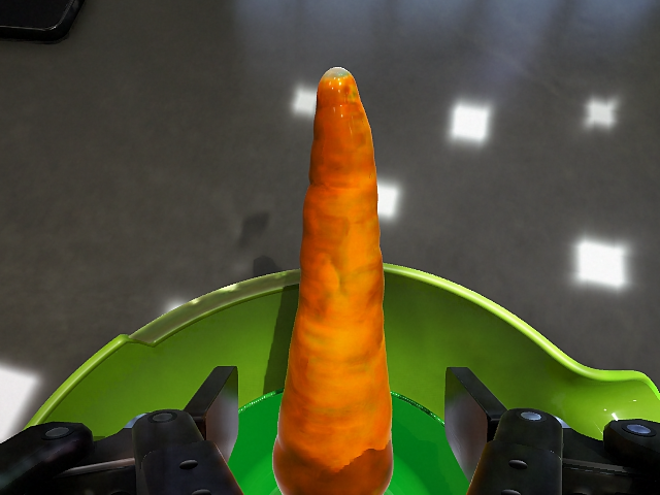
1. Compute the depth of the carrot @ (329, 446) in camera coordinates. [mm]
138
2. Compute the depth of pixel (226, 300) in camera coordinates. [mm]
162
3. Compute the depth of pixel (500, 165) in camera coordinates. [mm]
287
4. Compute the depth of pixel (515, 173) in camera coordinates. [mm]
285
